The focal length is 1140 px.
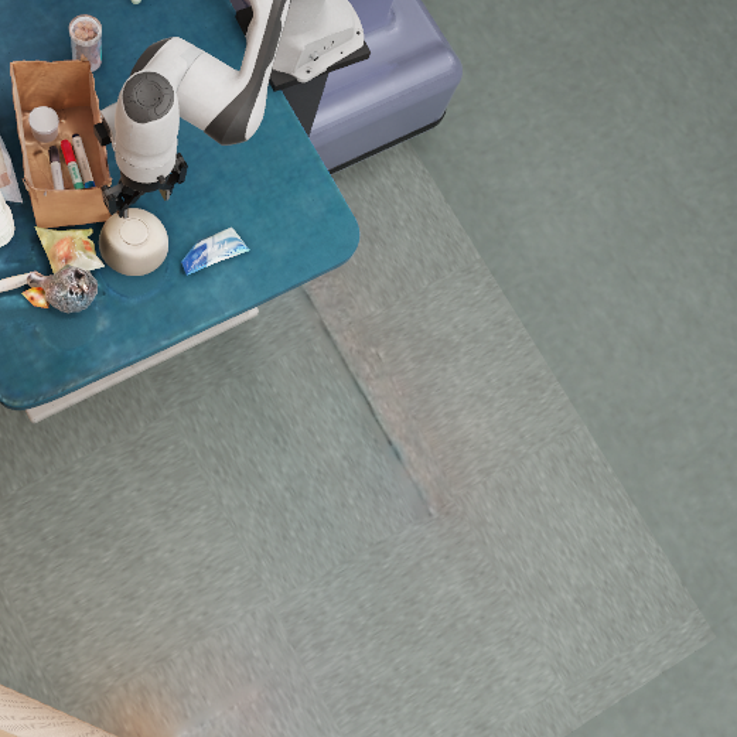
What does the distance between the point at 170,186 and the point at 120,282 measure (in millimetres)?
249

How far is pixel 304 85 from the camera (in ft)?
7.210

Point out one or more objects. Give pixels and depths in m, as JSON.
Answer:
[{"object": "box", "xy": [77, 115], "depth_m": 2.027}]

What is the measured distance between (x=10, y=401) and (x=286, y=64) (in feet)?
2.594

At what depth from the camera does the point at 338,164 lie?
2.728 m

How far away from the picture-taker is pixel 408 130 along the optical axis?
2774mm

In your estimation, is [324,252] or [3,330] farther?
[324,252]

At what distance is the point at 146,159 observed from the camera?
159.2 cm

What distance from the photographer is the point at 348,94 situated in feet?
8.329

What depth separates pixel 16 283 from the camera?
189.1cm

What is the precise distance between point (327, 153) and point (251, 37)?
1.084 m

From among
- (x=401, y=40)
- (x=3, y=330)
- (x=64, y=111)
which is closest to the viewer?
(x=3, y=330)

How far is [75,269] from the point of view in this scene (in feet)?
6.201

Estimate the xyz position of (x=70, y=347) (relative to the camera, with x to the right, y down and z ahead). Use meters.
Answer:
(-0.504, -0.036, 1.906)

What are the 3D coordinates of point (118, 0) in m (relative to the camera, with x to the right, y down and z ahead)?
(-0.467, -0.687, 2.115)

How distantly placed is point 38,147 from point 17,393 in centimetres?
45.2

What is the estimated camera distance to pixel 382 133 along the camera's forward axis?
8.843 feet

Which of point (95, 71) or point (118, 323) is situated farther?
point (95, 71)
